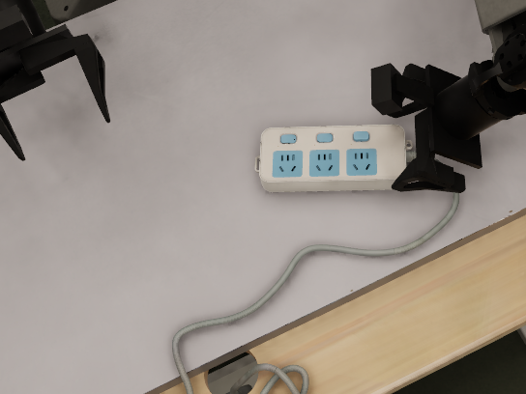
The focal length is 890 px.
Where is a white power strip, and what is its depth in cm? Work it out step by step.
Location: (370, 157)
Opposite edges: (334, 125), (336, 190)
Span in pixels = sqrt((336 - 334)^2 + (190 - 125)^2) = 65 px
Real span ≈ 7.6 cm
Distance = focal length * real span / span in pixels = 890 * 7.6 / 65 = 104.1 cm
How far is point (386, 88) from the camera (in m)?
0.873
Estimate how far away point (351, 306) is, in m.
0.977
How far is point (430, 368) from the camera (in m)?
0.937
